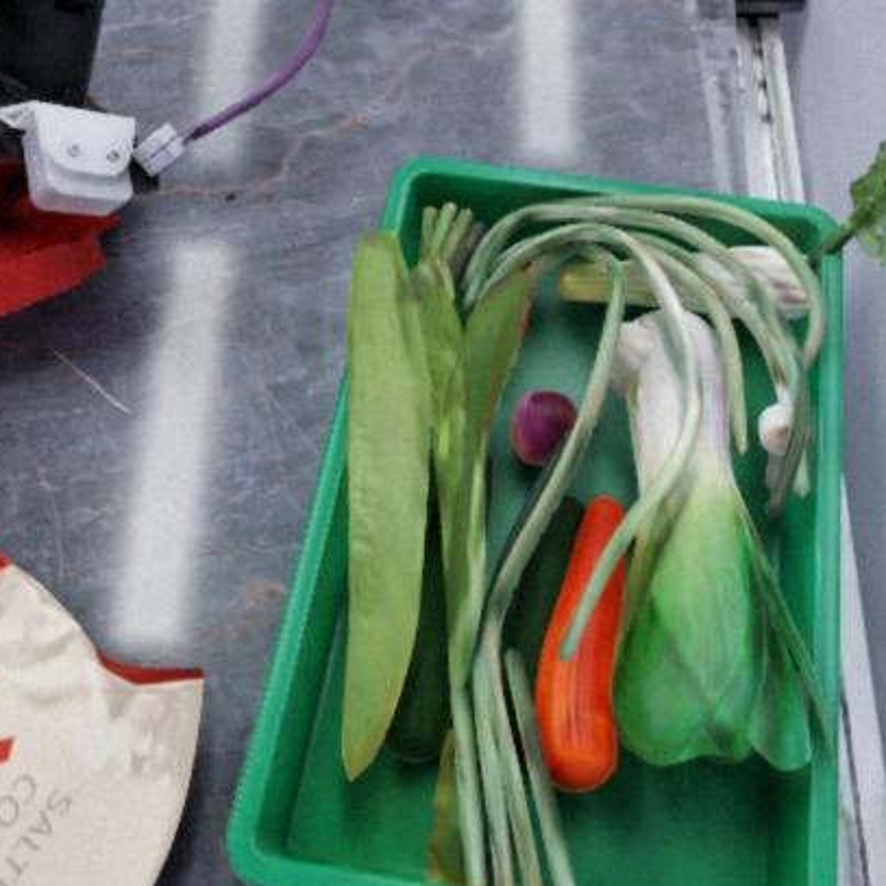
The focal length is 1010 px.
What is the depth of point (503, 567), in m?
0.46
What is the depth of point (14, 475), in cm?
54.6
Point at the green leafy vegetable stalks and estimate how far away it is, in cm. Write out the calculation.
Position in the image: (416, 384)
Opposite edges: (366, 766), (444, 259)
Size in pixels = sqrt((444 - 366)**2 + (766 - 259)**2) = 513 px
Physical size ~ 25.5 cm
Depth = focal length * physical size / size in pixels = 1010 * 25.5 / 513 = 50.2 cm
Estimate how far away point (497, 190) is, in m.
0.56
